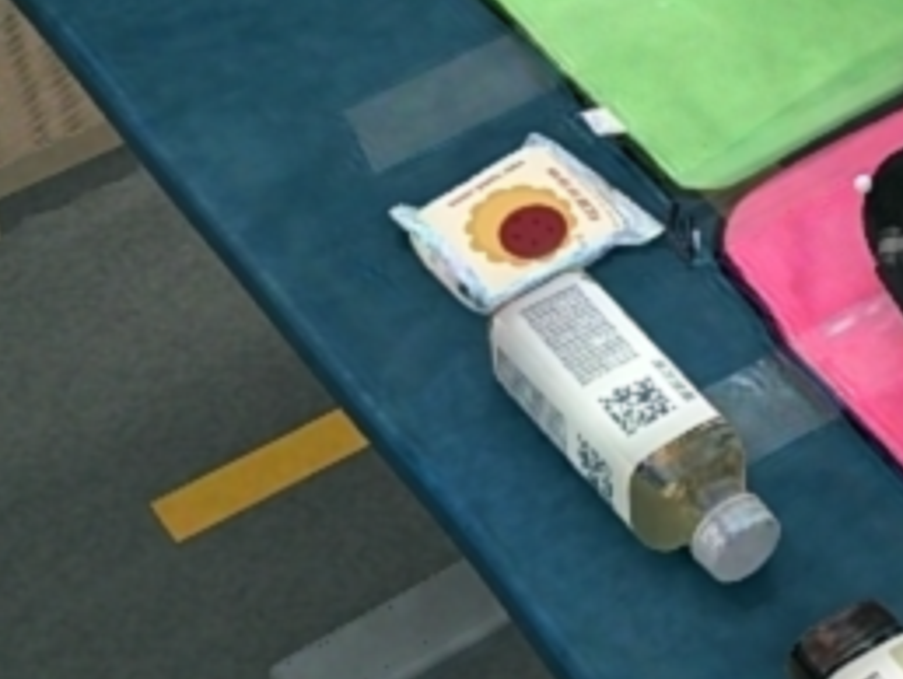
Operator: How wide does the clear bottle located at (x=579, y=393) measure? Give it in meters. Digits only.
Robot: 0.07
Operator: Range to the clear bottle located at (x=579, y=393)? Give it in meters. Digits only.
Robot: 1.55
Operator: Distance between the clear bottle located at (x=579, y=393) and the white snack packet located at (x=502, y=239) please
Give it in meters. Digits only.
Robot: 0.15
